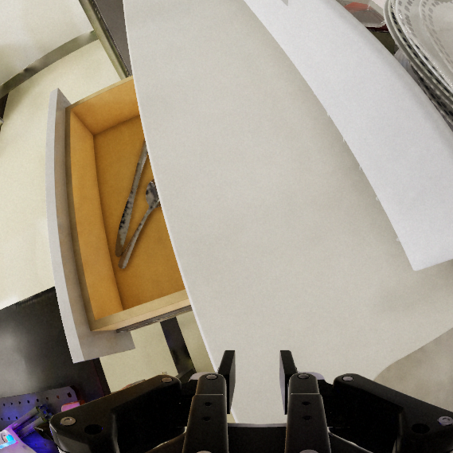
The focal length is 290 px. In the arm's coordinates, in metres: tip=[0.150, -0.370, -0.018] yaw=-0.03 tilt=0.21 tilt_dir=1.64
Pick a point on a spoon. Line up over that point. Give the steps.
Spoon: pixel (155, 201)
Spot straight below the gripper: (258, 350)
Offset right in the picture ≈ -0.167 m
Offset up in the picture ≈ 0.202 m
Picture right, in the arm's axes = (cos(yaw), sin(yaw)) = (cos(-0.03), sin(-0.03)) = (1.000, -0.030)
Picture up, in the arm's axes = (-sin(yaw), cos(yaw)) = (0.030, 1.000)
Move = offset right × picture right + offset up × picture up = -0.167 × (1.000, -0.030) + 0.202 × (0.030, 1.000) = (-0.161, 0.207) m
Goal = tip + move = (0.150, -0.370) + (-0.161, 0.207) = (-0.011, -0.163) m
Distance to move = √((-0.161)² + 0.207²) = 0.262 m
Lined up to begin with (within 0.02 m)? 0.262 ≥ 0.02, so no
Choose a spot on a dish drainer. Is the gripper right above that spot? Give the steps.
Dish drainer: pixel (384, 128)
Spot straight below the gripper: (258, 350)
Offset right in the picture ≈ 0.090 m
Offset up in the picture ≈ 0.154 m
Picture right, in the arm's axes = (cos(yaw), sin(yaw)) = (cos(-0.03), sin(-0.03)) = (1.000, -0.030)
Picture up, in the arm's axes = (-sin(yaw), cos(yaw)) = (0.030, 1.000)
Move = offset right × picture right + offset up × picture up = 0.090 × (1.000, -0.030) + 0.154 × (0.030, 1.000) = (0.095, 0.151) m
Goal = tip + move = (0.150, -0.370) + (0.095, 0.151) = (0.245, -0.219) m
Distance to move = √(0.095² + 0.151²) = 0.178 m
Lined up (within 0.02 m)? 0.178 ≥ 0.02, so no
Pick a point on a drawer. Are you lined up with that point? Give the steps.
Drawer: pixel (77, 152)
Spot straight below the gripper: (258, 350)
Offset right in the picture ≈ -0.299 m
Offset up in the picture ≈ 0.274 m
Picture right, in the arm's axes = (cos(yaw), sin(yaw)) = (cos(-0.03), sin(-0.03)) = (1.000, -0.030)
Picture up, in the arm's axes = (-sin(yaw), cos(yaw)) = (0.030, 1.000)
Move = offset right × picture right + offset up × picture up = -0.299 × (1.000, -0.030) + 0.274 × (0.030, 1.000) = (-0.291, 0.283) m
Goal = tip + move = (0.150, -0.370) + (-0.291, 0.283) = (-0.141, -0.087) m
Distance to move = √((-0.291)² + 0.283²) = 0.406 m
Lined up (within 0.02 m)? 0.406 ≥ 0.02, so no
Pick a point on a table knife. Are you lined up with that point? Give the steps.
Table knife: pixel (130, 205)
Spot straight below the gripper: (258, 350)
Offset right in the picture ≈ -0.212 m
Offset up in the picture ≈ 0.199 m
Picture right, in the arm's axes = (cos(yaw), sin(yaw)) = (cos(-0.03), sin(-0.03)) = (1.000, -0.030)
Picture up, in the arm's axes = (-sin(yaw), cos(yaw)) = (0.030, 1.000)
Move = offset right × picture right + offset up × picture up = -0.212 × (1.000, -0.030) + 0.199 × (0.030, 1.000) = (-0.206, 0.205) m
Goal = tip + move = (0.150, -0.370) + (-0.206, 0.205) = (-0.056, -0.165) m
Distance to move = √((-0.206)² + 0.205²) = 0.291 m
Lined up (within 0.02 m)? 0.291 ≥ 0.02, so no
